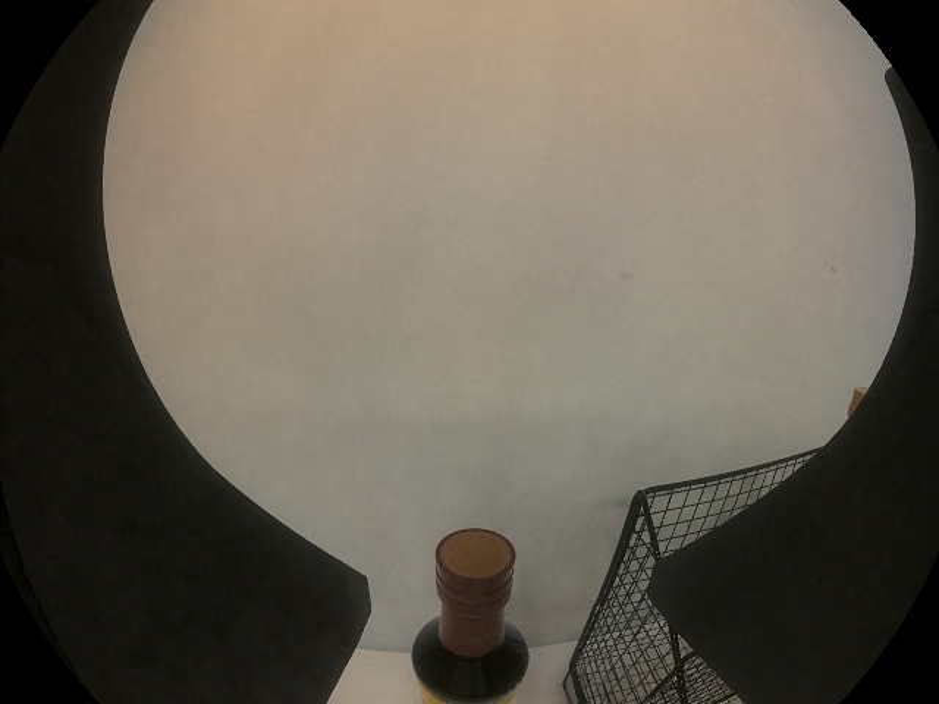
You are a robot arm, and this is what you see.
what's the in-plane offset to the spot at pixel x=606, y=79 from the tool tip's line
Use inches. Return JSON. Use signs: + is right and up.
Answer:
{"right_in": 3, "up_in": 10}
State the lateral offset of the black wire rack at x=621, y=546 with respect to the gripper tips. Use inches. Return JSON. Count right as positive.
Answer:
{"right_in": 3}
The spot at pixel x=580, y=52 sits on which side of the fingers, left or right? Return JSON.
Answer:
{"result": "right"}
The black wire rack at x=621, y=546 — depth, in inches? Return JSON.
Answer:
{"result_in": 7}
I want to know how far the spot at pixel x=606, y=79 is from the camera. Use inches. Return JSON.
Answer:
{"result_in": 7}
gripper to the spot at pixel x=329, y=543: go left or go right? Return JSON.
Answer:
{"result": "left"}
